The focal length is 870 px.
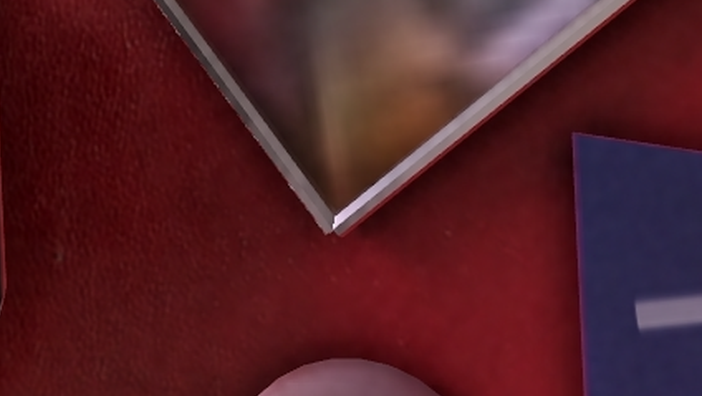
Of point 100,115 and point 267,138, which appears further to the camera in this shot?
point 100,115

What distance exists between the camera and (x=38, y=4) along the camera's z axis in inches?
8.88

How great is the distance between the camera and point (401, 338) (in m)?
0.215

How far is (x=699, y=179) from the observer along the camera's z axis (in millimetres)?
187

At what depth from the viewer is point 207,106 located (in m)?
0.219

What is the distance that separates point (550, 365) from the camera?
208 millimetres

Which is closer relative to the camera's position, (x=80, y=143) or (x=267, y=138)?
(x=267, y=138)

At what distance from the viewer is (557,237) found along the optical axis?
0.206m

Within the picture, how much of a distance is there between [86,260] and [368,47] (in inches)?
3.75

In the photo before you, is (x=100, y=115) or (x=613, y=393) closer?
(x=613, y=393)

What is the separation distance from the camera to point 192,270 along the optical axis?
0.224 metres

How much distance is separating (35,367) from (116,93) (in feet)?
0.254

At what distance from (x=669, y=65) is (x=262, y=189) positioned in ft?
0.331

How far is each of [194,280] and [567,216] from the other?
0.095 meters

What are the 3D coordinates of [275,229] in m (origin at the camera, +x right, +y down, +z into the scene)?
(-0.019, 0.008, 0.218)

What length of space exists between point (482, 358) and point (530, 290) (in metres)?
0.020

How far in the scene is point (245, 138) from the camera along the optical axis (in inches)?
8.58

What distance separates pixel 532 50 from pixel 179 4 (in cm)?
8.3

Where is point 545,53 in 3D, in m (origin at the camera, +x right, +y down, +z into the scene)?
(0.042, -0.031, 0.188)

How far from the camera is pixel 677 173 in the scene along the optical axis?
18.8 centimetres

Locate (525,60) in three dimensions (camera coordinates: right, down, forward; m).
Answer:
(0.038, -0.030, 0.189)
